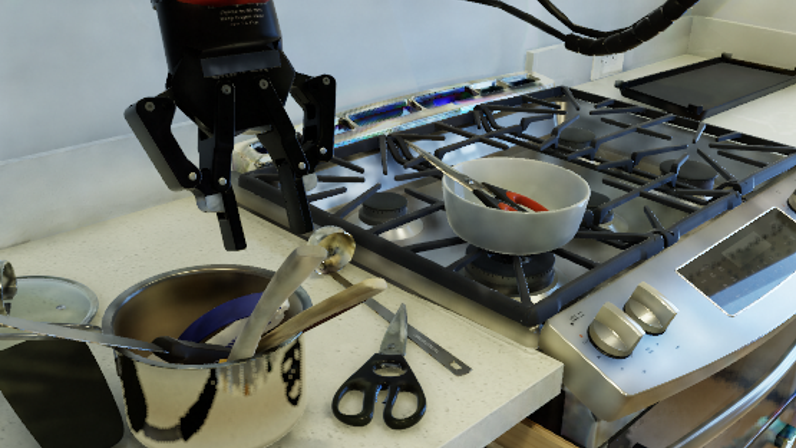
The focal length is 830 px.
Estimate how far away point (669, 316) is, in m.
0.89
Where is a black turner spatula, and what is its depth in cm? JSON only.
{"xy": [92, 420], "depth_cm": 70.6}
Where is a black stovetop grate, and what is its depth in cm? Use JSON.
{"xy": [704, 128], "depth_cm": 149.2}
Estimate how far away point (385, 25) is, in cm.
139.7
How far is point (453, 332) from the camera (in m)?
0.90
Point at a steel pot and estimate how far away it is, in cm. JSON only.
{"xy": [157, 392], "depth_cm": 65.9}
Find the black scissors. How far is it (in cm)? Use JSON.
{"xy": [369, 381], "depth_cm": 79.4}
